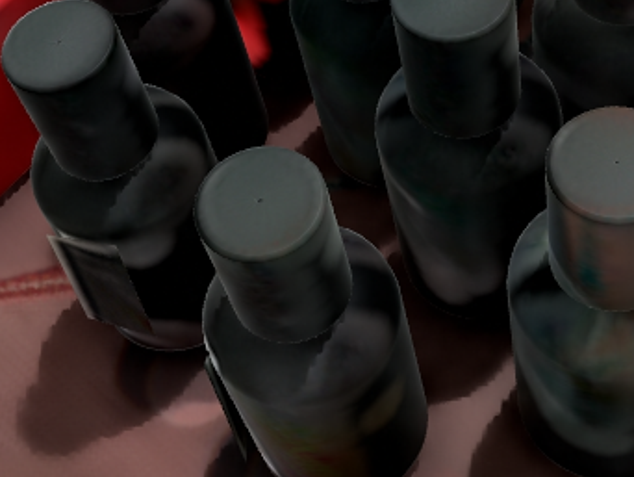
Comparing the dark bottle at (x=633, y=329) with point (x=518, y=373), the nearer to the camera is the dark bottle at (x=633, y=329).
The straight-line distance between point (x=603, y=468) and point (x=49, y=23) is 13 centimeters.
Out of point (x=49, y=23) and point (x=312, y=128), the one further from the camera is point (x=312, y=128).
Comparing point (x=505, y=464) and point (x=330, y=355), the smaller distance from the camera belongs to point (x=330, y=355).
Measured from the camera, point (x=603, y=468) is 25 centimeters away.
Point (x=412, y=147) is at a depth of 23 centimeters.
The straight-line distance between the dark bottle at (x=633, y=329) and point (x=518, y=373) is 4 centimeters.
